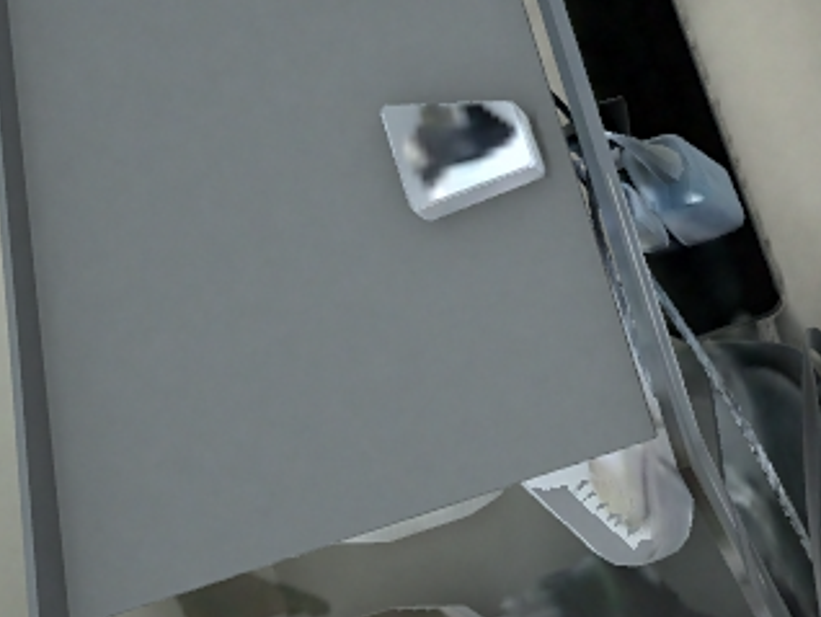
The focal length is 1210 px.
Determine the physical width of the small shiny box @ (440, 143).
4.8 centimetres
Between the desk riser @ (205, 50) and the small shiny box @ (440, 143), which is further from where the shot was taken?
The desk riser
